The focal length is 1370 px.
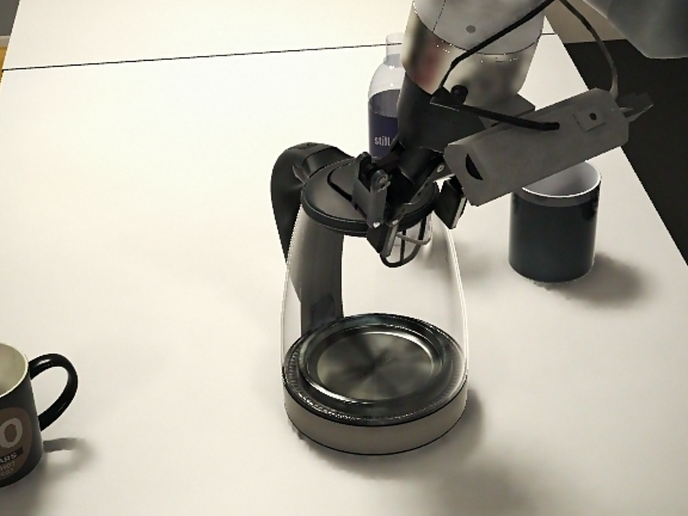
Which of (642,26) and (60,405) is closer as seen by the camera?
(642,26)

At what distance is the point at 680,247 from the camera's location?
2750mm

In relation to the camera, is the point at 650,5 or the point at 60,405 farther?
the point at 60,405

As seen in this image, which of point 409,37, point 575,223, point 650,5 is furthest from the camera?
point 575,223

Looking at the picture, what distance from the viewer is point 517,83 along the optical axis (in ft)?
2.998

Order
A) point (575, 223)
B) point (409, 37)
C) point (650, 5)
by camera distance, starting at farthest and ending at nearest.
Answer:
point (575, 223), point (409, 37), point (650, 5)

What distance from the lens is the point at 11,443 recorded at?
3.661 feet

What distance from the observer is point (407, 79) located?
94.0 cm

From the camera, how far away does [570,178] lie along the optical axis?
1383 millimetres

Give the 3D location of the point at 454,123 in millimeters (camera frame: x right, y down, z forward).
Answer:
(75, -91, 929)

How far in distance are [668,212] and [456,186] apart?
6.262ft

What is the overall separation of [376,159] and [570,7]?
0.237 meters

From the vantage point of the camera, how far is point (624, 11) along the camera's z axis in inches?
33.97

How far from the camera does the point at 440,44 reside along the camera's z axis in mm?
883

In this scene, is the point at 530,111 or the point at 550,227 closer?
the point at 530,111

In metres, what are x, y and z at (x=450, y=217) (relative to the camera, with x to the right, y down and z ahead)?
(0.084, -0.031, 1.070)

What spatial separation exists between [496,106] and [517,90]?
2.1 centimetres

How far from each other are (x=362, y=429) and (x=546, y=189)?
1.280 ft

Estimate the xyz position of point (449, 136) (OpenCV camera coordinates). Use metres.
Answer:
(0.072, -0.083, 0.939)

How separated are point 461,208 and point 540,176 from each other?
16.9 centimetres

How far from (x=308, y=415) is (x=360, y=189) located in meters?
0.248

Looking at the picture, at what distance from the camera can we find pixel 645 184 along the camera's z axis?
2964 millimetres

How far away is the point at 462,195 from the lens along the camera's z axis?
3.457 ft
